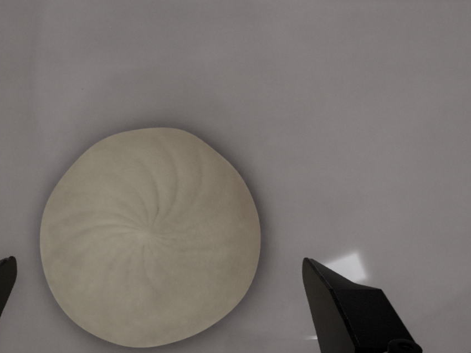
how far to strafe and how far to raise or lower to aim at the point at (191, 120)
(in meters) Tell me briefly. Jog 0.009 m right and 0.032 m up.
Shift needed to aim at the point at (424, 58), excluding any forward motion (meters)? Tell me briefly. You'd go 0.101 m right and 0.055 m up.
wrist camera vertical offset from the gripper's centerline to the point at (376, 182)
(in meters) Tell me briefly. Move 0.009 m up.
What left-right shift would put the TCP in line with the point at (376, 182) (meters)? Tell me briefly. Approximately 0.081 m right.
